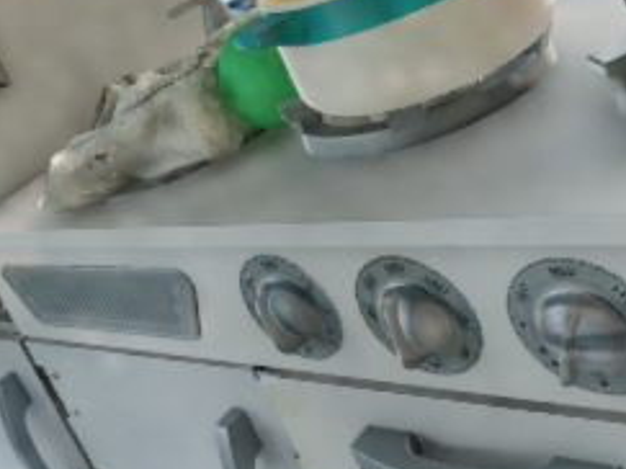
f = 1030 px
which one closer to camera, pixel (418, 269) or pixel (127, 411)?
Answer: pixel (418, 269)
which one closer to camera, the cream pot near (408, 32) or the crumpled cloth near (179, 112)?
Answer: cream pot
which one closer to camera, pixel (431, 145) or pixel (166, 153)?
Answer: pixel (431, 145)
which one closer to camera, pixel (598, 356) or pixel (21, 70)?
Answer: pixel (598, 356)
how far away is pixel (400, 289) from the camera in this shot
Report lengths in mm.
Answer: 438
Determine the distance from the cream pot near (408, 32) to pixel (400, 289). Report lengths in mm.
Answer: 105
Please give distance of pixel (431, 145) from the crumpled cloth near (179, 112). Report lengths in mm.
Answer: 162
